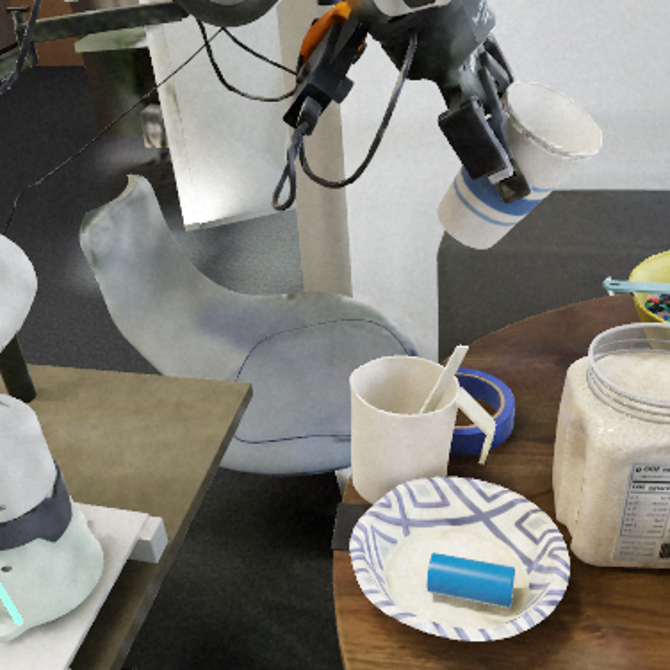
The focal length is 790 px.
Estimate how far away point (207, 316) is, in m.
2.10
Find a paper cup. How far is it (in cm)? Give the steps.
Location: (562, 125)
Opposite edges: (506, 89), (598, 150)
Size in pixels = √((598 − 506)² + (150 − 89)²) = 110 px
True size ≈ 8.4 cm
Depth = focal length × true size / size in pixels = 790 × 8.4 / 110 = 60.3 cm
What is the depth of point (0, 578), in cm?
81.0
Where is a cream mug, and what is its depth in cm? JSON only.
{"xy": [407, 435], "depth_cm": 59.5}
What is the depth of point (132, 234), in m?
2.04
